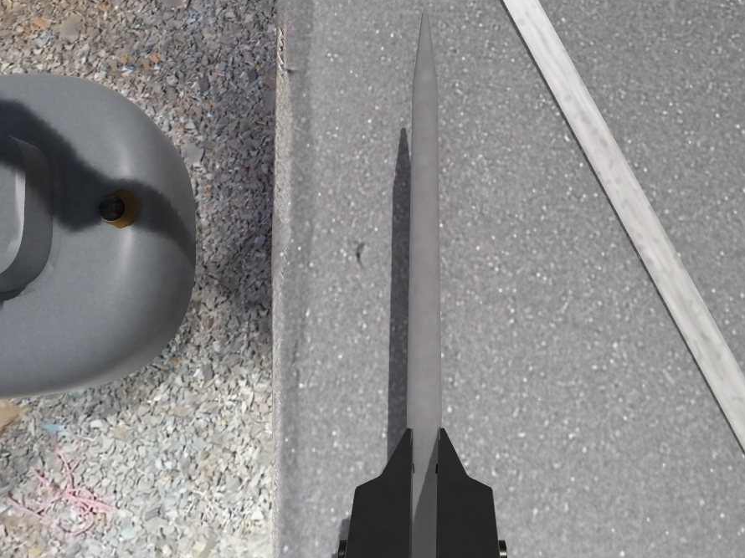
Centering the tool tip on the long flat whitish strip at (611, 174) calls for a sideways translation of 74 mm right.
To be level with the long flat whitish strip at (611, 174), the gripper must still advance 86 mm.
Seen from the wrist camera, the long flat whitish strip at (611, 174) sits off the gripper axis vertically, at 57 mm up.
